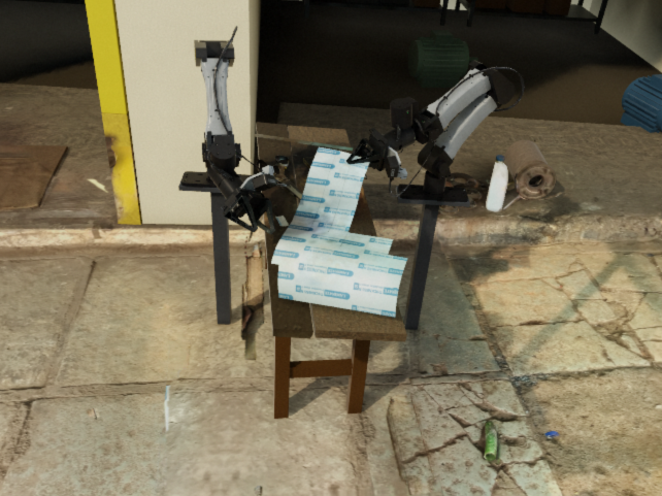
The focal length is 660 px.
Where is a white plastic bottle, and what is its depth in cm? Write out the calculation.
Location: (496, 198)
Edge pixels: (492, 210), (503, 163)
Size in pixels = √((503 - 492)² + (210 - 163)²) = 48 px
True size ≈ 19.5 cm
Depth = focal length × true size / size in pixels = 660 × 19.5 / 48 = 268.1 cm
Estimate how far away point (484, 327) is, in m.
2.250
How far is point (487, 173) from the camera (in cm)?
290.2
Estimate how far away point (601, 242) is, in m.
2.703
